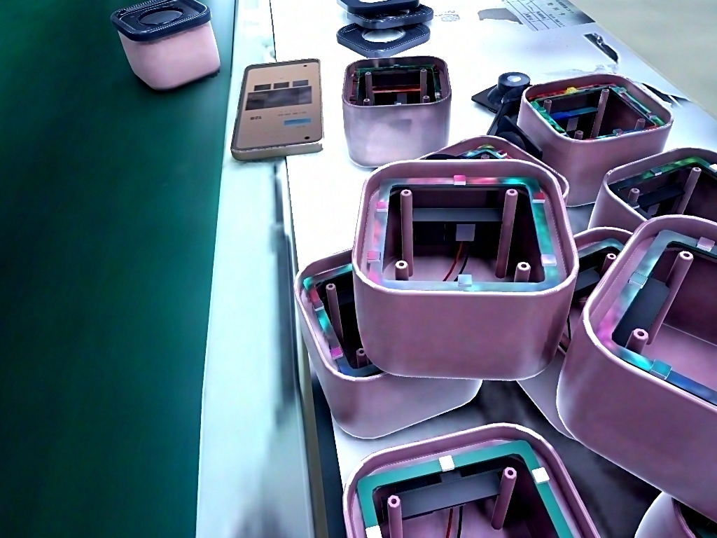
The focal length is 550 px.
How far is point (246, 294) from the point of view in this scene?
358 mm

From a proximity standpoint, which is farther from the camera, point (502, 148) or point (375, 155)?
point (375, 155)

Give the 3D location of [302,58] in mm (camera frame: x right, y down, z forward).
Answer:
(-62, -231, 603)

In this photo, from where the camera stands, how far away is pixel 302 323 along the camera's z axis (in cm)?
27.7

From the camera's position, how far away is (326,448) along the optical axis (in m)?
0.275

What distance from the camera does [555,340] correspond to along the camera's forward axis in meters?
0.210

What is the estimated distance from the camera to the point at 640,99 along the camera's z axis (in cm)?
39.2

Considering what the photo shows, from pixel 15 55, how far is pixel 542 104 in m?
0.648

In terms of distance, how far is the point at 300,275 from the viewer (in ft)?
0.934

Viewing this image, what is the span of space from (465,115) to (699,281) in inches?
12.06

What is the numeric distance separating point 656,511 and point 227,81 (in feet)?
1.794

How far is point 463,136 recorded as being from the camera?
0.468m

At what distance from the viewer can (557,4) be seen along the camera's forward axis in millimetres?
657

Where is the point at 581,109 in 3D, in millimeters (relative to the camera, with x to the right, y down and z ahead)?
(168, -120, 415)

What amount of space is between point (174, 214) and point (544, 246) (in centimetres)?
31.2

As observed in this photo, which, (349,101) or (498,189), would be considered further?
(349,101)

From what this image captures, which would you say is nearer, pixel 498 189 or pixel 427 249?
pixel 498 189
